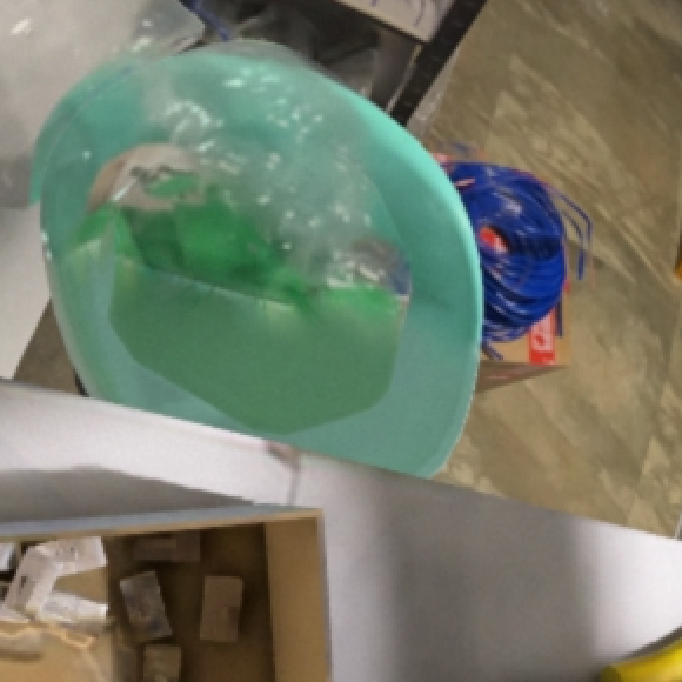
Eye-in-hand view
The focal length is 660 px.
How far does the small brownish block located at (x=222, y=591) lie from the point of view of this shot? 19.7 centimetres
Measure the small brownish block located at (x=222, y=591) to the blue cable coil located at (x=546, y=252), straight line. 88.0 centimetres
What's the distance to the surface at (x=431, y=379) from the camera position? 55.6 centimetres
